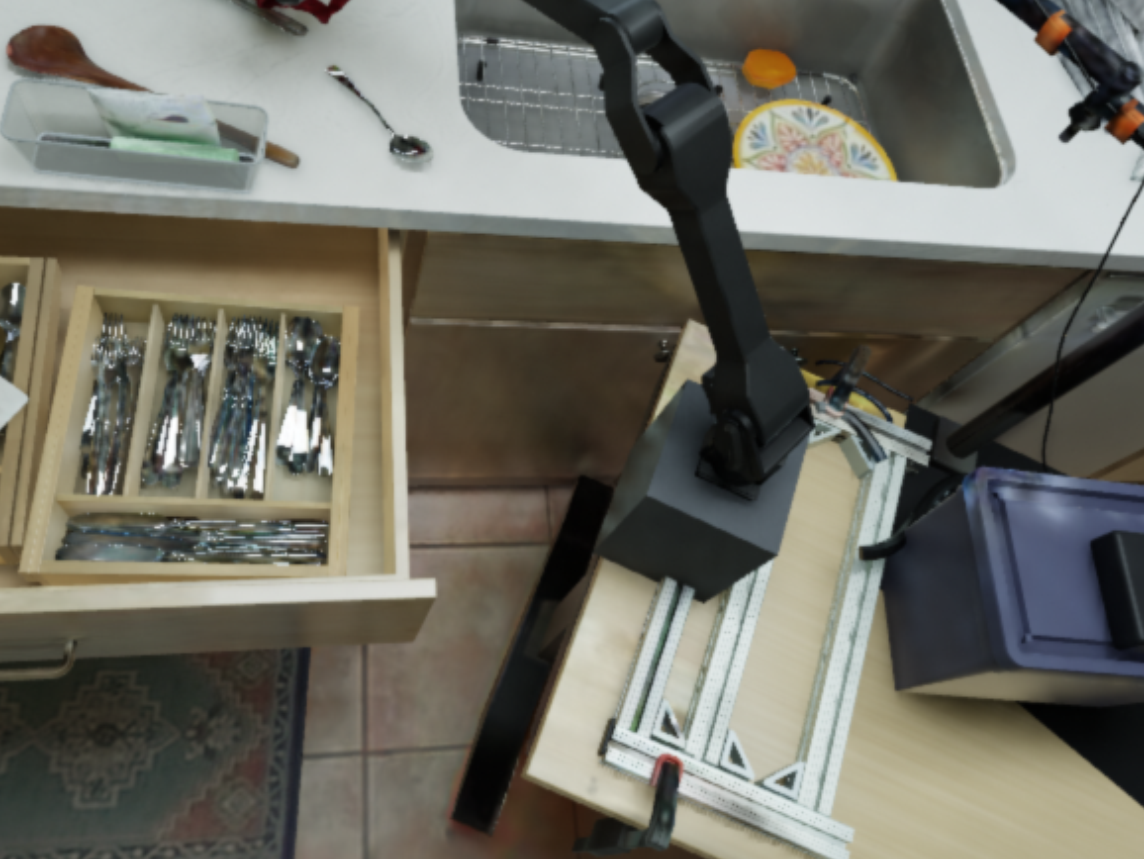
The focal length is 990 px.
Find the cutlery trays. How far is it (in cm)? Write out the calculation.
Pixel: (141, 400)
Edge pixels: (45, 434), (351, 457)
Span in pixels = √((351 − 45)² + (457 − 434)²) = 307 px
True span ≈ 29.9 cm
Depth = focal length × true span / span in pixels = 990 × 29.9 / 307 = 96.4 cm
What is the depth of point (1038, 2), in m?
0.91
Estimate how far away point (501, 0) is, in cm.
143.2
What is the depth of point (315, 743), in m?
1.62
